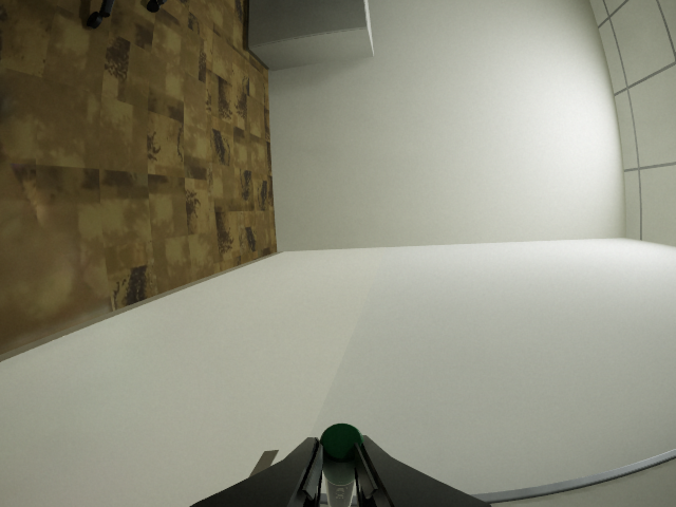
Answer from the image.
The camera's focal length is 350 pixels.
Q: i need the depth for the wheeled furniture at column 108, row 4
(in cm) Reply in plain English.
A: Close to 72.2 cm.
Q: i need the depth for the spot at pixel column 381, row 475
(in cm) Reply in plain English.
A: Close to 7.9 cm.
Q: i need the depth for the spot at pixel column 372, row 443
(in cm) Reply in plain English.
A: Close to 11.3 cm.
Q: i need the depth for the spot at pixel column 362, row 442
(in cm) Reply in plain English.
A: Close to 11.5 cm.
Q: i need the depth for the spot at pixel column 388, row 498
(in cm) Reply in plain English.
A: Close to 6.5 cm.
